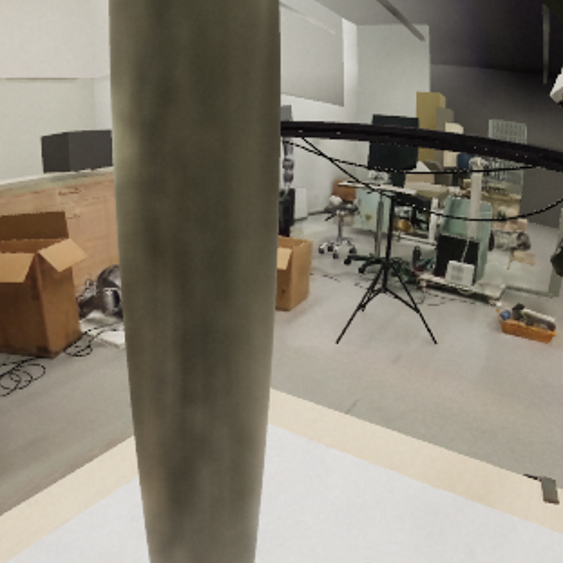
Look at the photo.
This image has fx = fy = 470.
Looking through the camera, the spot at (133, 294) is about 4.9 centimetres away.
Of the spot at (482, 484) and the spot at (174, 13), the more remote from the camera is the spot at (482, 484).
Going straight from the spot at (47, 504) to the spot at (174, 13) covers 46.9 centimetres.
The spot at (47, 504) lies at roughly 37.7 centimetres from the camera.
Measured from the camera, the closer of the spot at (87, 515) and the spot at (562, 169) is the spot at (87, 515).
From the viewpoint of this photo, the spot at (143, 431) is 5.5 centimetres away.
